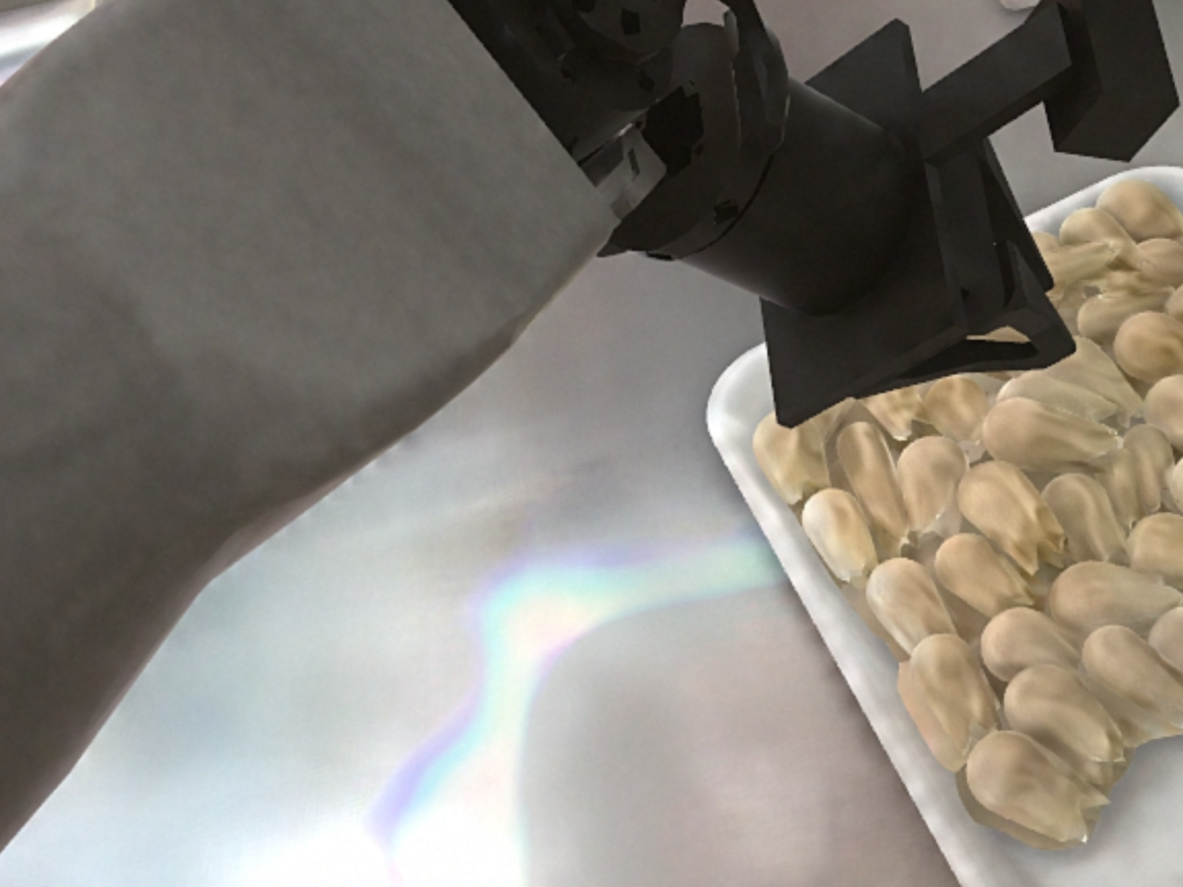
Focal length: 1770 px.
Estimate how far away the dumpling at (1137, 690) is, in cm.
61.7
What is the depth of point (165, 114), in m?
0.295
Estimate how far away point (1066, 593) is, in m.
0.658
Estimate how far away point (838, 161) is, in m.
0.462
